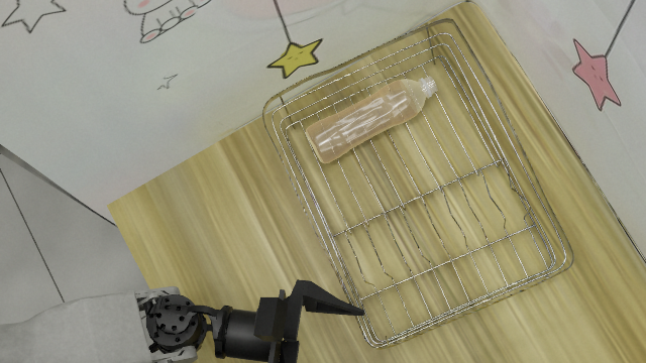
1. I'd like the distance from the camera to the orange drink bottle at (381, 116). Answer in m. Format: JSON
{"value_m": 1.141}
2. What depth would a depth sensor at the camera report for the spot at (352, 205)? Answer in m. Format: JSON
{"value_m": 1.196}
3. What is the depth value of the spot at (603, 276)? Answer in m. Format: JSON
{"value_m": 1.128}
4. Depth estimate for the spot at (467, 234), please. Answer in m. Format: JSON
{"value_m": 1.165}
5. Looking at this photo, what's the depth of the spot at (297, 144)? Answer in m. Format: JSON
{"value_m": 1.233}
6. Please verify whether the lens is less than 3 m from the spot at (465, 70). Format: JSON
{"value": true}
